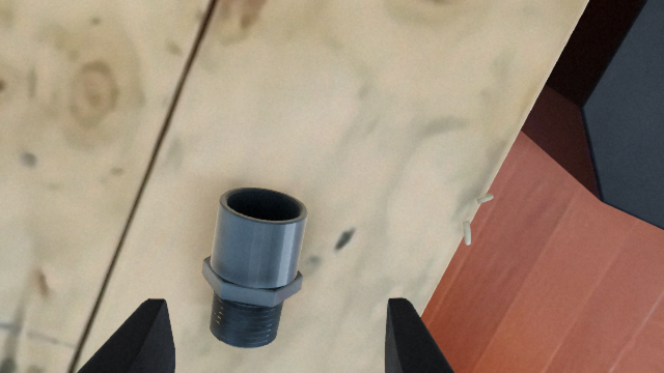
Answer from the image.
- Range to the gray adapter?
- Looks like 23.8 centimetres.
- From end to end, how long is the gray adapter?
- That's around 4.7 centimetres.
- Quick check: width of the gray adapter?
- It's about 2.9 centimetres across.
